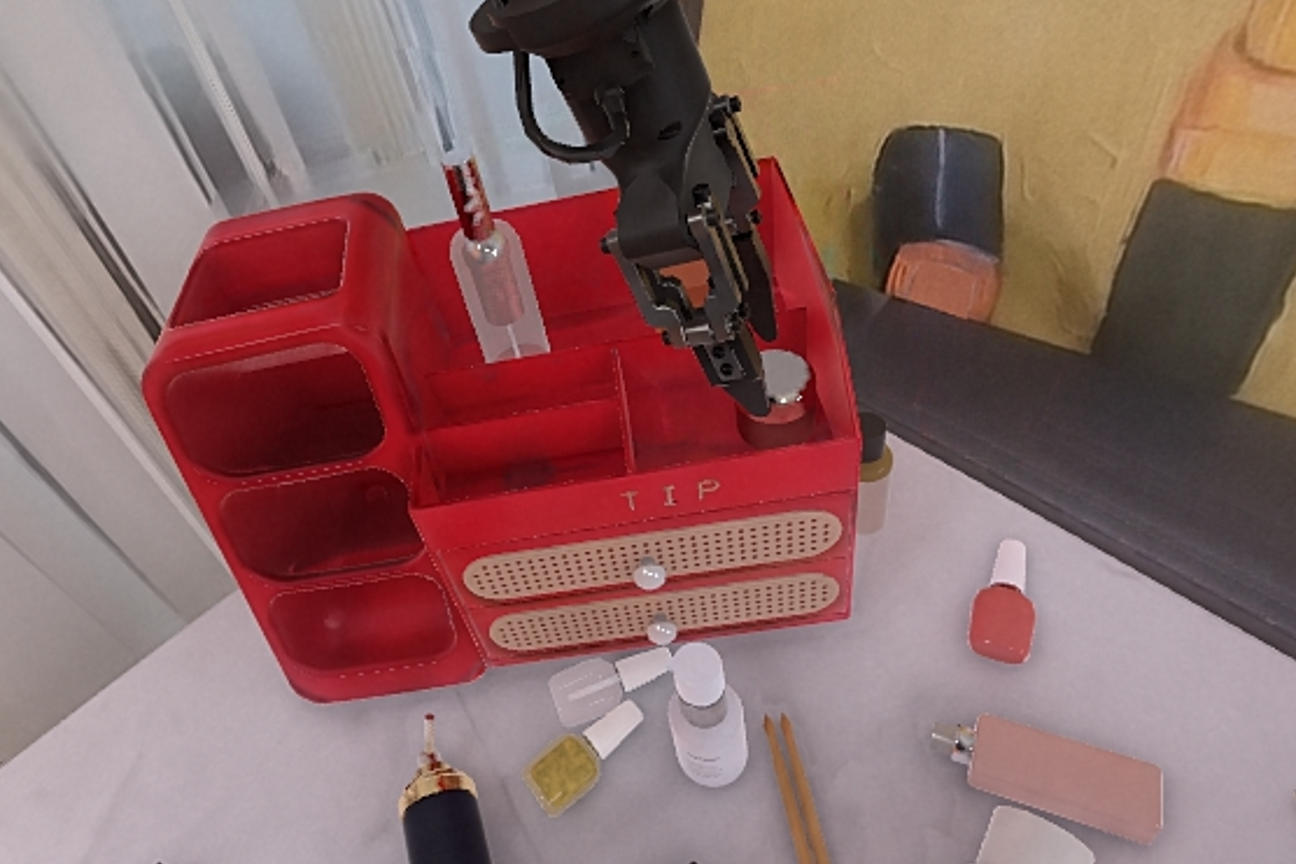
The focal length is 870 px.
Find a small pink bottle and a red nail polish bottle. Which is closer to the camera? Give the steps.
Small pink bottle: pixel (1085, 778), depth ≈ 42.1 cm
Red nail polish bottle: pixel (1010, 620), depth ≈ 48.7 cm
Depths: 42.1 < 48.7
Closer to the camera: small pink bottle
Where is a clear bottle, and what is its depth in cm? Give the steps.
Position in the image: (502, 301)
Edge pixels: (466, 303), (531, 282)
Size in pixels = √((531 - 466)² + (303 - 282)²) = 68 px
Physical size ≈ 3.7 cm
Distance from the camera = focal length · physical size / size in pixels = 870 · 3.7 / 68 = 47.3 cm
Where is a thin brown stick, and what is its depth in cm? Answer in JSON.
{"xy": [779, 767], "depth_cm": 47.0}
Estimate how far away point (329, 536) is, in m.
0.605
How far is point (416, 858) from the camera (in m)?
0.445
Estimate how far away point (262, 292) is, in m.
0.515
